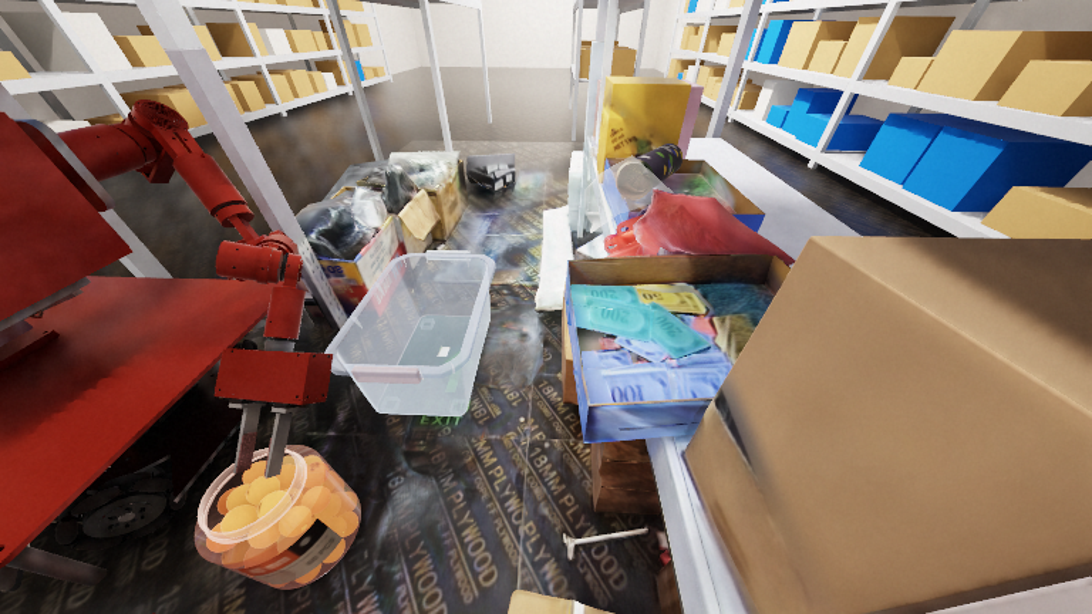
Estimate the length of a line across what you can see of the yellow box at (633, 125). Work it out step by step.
True size ≈ 19.7 cm
Edge pixels: (600, 122), (680, 131)
Size in the image = √((680 - 600)² + (131 - 122)²) = 81 px
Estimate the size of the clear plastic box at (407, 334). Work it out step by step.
True size ≈ 45.2 cm
Edge pixels: (387, 413), (429, 250)
Size in the image = √((429 - 387)² + (413 - 250)²) = 168 px
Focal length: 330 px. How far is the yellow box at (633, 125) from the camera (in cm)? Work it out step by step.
Depth = focal length × true size / size in the image = 330 × 19.7 / 81 = 80.3 cm
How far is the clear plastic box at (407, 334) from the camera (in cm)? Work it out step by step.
Depth = focal length × true size / size in the image = 330 × 45.2 / 168 = 88.8 cm
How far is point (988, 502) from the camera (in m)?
0.110
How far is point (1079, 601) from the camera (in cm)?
7.4
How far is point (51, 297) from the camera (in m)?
0.516
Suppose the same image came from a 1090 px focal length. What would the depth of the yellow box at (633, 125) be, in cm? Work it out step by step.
Depth = focal length × true size / size in the image = 1090 × 19.7 / 81 = 265.1 cm
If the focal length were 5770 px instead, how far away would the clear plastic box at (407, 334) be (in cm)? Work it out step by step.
Depth = focal length × true size / size in the image = 5770 × 45.2 / 168 = 1552.4 cm
